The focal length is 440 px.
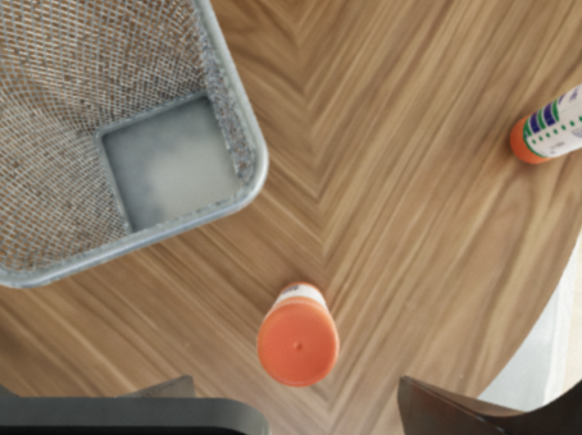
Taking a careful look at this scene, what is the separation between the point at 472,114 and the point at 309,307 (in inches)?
6.69

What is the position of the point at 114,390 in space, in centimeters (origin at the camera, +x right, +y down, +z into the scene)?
(-9.7, 9.6, 24.4)

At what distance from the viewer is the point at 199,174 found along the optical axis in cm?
25.0

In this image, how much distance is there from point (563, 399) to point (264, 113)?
0.216 meters

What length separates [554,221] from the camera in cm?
24.4

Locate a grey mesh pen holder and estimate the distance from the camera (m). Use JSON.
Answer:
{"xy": [141, 156], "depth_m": 0.252}

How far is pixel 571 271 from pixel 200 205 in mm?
763

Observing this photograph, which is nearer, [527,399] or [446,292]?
[446,292]

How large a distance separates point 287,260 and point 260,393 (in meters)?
0.075

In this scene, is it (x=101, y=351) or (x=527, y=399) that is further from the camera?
(x=527, y=399)

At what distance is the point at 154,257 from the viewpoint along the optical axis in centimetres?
25.0

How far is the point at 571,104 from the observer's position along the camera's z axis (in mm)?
191

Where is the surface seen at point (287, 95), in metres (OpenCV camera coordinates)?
(-0.002, -0.070, 0.255)

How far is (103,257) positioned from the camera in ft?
0.459

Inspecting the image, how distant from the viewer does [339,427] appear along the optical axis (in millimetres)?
239

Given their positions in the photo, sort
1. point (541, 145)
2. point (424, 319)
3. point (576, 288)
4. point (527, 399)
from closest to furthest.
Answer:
point (541, 145)
point (424, 319)
point (527, 399)
point (576, 288)

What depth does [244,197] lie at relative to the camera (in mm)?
141

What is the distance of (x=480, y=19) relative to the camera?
0.255 meters
